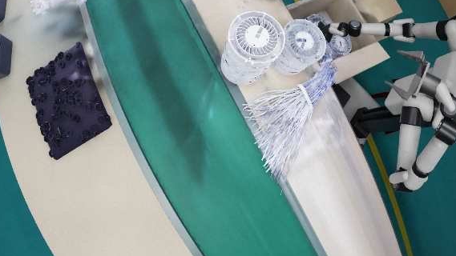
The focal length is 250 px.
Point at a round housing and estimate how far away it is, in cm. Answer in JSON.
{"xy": [315, 42], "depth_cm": 79.9}
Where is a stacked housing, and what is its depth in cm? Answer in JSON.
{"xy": [240, 23], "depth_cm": 66.4}
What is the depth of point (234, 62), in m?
0.714
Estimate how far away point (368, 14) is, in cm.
126.8
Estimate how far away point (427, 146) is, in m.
0.558
